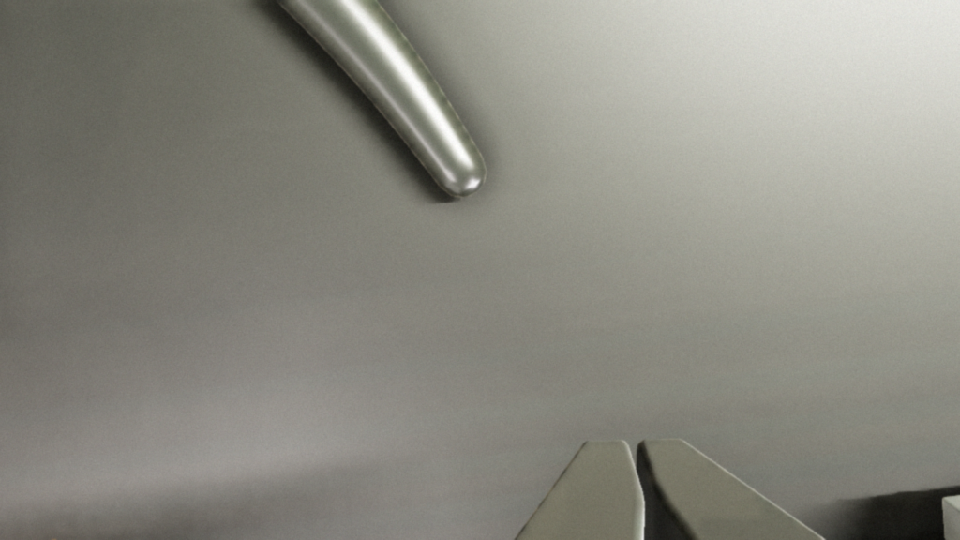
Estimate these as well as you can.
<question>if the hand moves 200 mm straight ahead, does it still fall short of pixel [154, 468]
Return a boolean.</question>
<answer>False</answer>
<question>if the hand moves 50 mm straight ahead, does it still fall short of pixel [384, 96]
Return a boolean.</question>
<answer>True</answer>
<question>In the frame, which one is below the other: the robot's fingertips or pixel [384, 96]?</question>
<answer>The robot's fingertips appear below pixel [384, 96] in the frame.</answer>
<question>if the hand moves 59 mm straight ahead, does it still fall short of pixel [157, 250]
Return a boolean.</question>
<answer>True</answer>
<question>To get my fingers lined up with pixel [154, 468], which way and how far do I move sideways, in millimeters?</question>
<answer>That's 69 mm left.</answer>
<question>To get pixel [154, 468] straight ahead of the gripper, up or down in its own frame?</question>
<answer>The gripper should go down.</answer>
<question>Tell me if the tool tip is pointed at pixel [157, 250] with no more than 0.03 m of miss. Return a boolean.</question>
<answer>False</answer>
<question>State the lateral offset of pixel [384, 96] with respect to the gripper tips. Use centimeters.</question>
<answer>Looks like 3.0 cm left.</answer>
